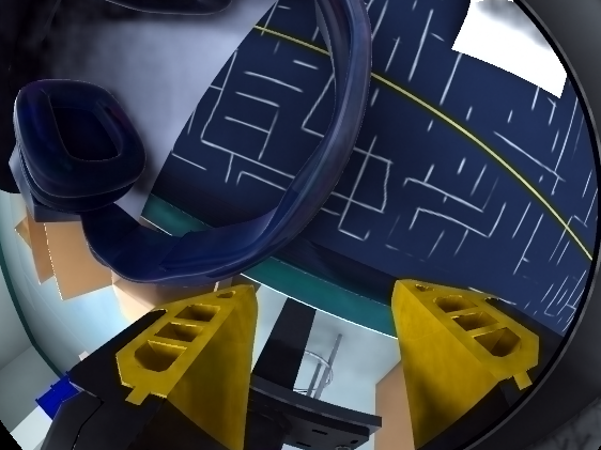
| the dark blue headphones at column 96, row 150 offset left or right of the gripper (cm) | 13.3 left |
| TCP lateral offset to pixel column 289, row 258 (cm) | 1.8 left |
| gripper advance to level with the dark blue headphones (cm) | 4.8 |
| left or right from the fingertips to pixel column 587, row 211 | right |
| gripper aim correction toward pixel column 502, row 1 (cm) | 10.2 right; 13.8 up |
| pixel column 502, row 1 depth (cm) | 8.5 |
| pixel column 289, row 258 approach depth from fingertips (cm) | 4.9 |
